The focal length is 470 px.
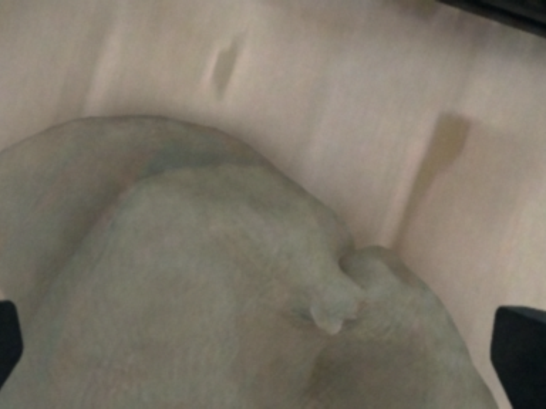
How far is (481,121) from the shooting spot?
0.194m

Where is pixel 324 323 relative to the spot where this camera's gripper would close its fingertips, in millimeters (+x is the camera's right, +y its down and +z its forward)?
(17, 13, 53)

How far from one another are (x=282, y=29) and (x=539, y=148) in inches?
4.65

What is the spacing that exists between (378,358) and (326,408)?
24 mm

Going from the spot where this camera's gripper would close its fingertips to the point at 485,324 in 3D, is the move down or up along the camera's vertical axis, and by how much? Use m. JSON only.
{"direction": "down", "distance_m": 0.031}

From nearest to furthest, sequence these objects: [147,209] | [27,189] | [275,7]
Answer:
[147,209]
[27,189]
[275,7]

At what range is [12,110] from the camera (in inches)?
7.90

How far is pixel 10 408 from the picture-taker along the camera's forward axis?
13.4 cm

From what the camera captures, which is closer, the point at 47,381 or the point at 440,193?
the point at 47,381

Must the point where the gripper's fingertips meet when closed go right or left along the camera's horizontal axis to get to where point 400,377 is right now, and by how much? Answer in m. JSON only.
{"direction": "right", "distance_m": 0.042}

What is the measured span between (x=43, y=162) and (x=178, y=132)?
47 mm

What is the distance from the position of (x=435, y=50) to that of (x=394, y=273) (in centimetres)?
10.3

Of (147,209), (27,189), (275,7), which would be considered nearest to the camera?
(147,209)

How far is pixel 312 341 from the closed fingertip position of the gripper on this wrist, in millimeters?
71

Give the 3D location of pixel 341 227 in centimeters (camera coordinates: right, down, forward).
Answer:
(2.4, 0.8, 16.0)

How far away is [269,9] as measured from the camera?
0.195m

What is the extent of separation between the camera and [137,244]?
12.2 cm

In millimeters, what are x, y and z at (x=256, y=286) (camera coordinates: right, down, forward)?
(-4, 23, 131)

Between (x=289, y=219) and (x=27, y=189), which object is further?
(x=27, y=189)

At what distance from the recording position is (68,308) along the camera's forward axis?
0.404 ft

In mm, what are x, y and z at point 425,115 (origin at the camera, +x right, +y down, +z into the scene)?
(64, -37, 195)

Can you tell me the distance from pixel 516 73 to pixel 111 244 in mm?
171

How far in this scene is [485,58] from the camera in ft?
0.632

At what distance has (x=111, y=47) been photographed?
0.198 meters

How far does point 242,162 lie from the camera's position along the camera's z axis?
0.143 m

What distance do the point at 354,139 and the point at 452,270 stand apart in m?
0.069

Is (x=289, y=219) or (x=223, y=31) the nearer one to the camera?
(x=289, y=219)
